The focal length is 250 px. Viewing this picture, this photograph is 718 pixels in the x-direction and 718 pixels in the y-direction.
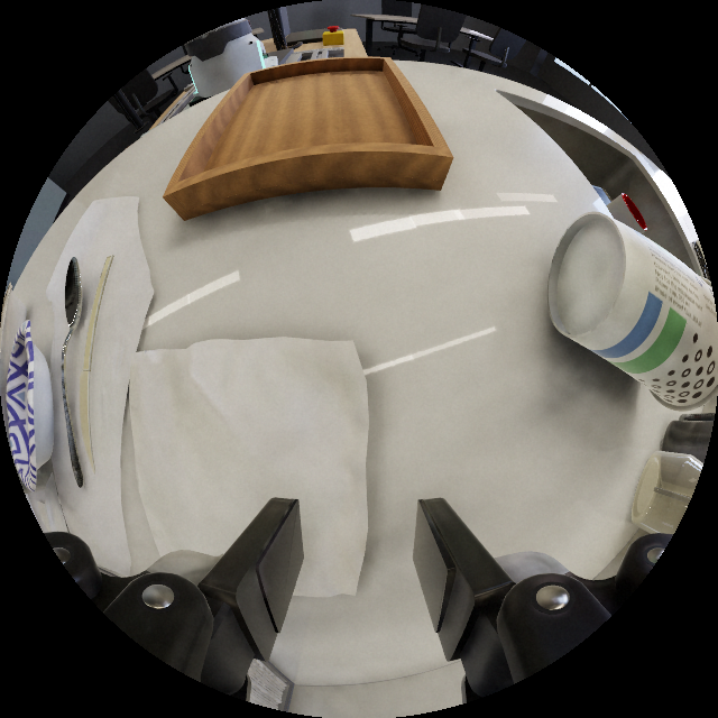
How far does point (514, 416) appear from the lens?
94 millimetres

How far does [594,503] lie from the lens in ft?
0.280

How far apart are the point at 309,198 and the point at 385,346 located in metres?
0.086

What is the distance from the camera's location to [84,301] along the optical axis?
10.0 centimetres

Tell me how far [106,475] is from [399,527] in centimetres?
17.7

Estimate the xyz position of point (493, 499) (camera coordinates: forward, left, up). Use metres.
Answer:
(0.089, -0.061, -0.064)

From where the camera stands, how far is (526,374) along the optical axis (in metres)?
0.096

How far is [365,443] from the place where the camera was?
0.086 m

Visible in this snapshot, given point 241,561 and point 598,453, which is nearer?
point 241,561

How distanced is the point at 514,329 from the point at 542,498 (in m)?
0.088

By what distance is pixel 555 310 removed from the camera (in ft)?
0.319

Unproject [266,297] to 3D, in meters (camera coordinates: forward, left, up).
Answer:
(0.100, 0.040, 0.026)

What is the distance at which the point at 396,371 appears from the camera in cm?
9.6

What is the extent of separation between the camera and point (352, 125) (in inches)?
4.26

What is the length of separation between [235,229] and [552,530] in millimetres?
237

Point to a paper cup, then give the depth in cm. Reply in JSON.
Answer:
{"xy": [608, 301], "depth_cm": 5.9}

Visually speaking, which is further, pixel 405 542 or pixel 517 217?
pixel 517 217

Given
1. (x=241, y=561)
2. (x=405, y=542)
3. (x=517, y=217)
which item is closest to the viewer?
(x=241, y=561)

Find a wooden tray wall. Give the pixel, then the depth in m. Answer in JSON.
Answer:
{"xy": [270, 174], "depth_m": 0.091}

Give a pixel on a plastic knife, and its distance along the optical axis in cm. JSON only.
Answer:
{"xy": [85, 417], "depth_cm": 8.7}
